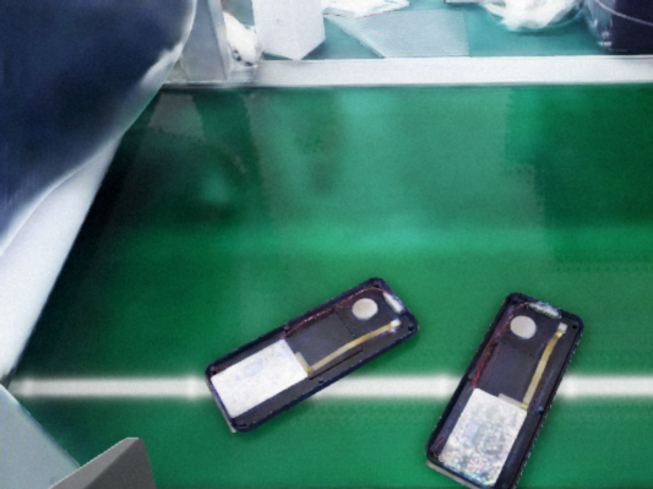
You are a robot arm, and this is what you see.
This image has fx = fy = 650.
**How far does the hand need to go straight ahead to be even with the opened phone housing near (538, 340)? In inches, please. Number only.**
10.8

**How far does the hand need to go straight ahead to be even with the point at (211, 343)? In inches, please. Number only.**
10.9

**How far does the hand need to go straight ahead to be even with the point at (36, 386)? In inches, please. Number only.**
9.7

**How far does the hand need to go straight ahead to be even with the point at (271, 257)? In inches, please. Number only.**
13.7

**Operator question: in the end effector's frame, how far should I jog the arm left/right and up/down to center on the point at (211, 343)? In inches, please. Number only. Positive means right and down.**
[-5.1, 6.9]

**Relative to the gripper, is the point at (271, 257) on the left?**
Yep

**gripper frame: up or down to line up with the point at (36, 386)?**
down

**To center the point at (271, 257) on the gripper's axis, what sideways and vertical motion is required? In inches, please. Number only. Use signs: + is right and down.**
[-3.9, 5.7]

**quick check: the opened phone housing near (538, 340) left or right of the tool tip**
right

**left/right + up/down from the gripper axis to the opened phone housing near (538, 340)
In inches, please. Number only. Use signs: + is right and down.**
[3.6, 6.5]

